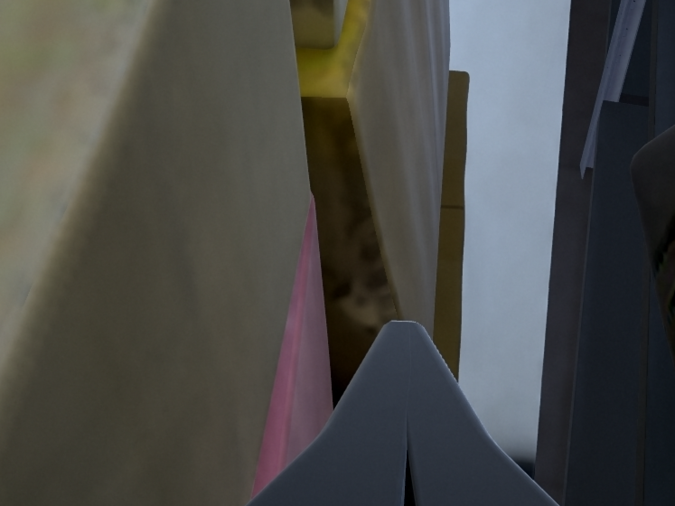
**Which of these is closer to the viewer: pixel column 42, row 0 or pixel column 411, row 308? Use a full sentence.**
Of pixel column 42, row 0 and pixel column 411, row 308, nearest the camera position is pixel column 42, row 0.

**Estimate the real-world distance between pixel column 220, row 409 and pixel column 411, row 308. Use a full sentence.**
From pixel column 220, row 409 to pixel column 411, row 308 it is 15.9 cm.

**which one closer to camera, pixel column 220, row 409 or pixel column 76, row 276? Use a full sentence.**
Of pixel column 76, row 276 and pixel column 220, row 409, the one nearer the lens is pixel column 76, row 276.

